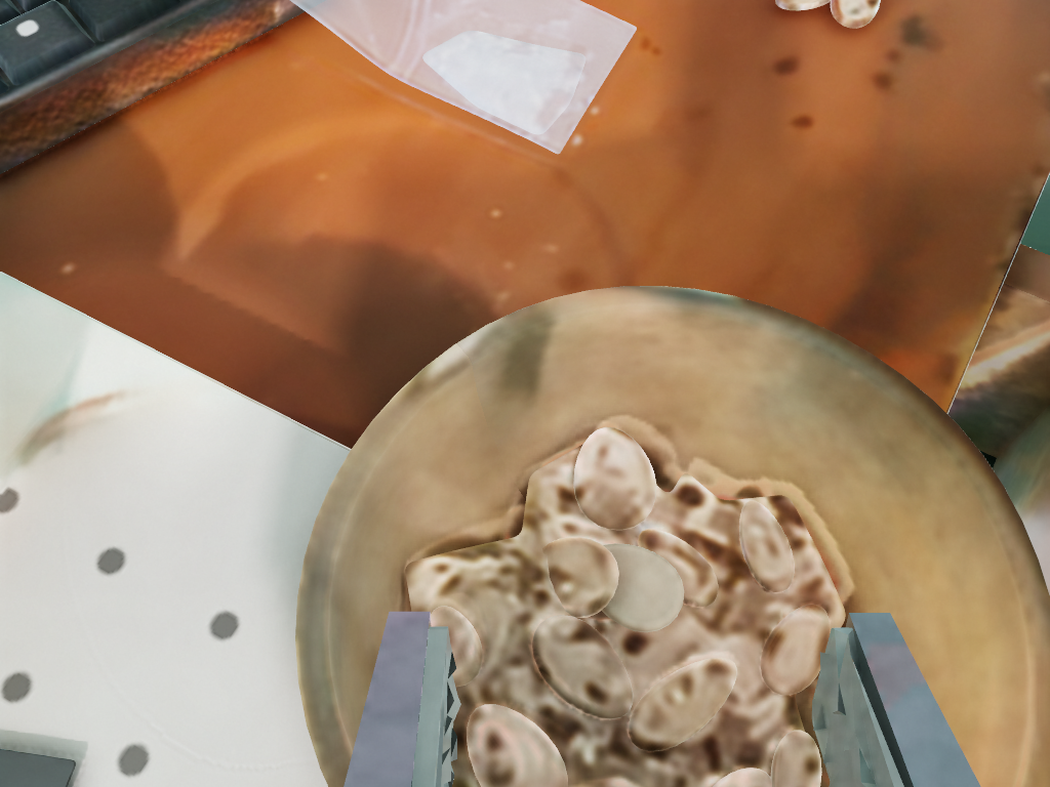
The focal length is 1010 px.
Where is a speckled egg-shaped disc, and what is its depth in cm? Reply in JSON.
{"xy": [615, 470], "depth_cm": 16.8}
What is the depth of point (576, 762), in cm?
14.5
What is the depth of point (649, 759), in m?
0.15
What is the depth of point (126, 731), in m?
0.17
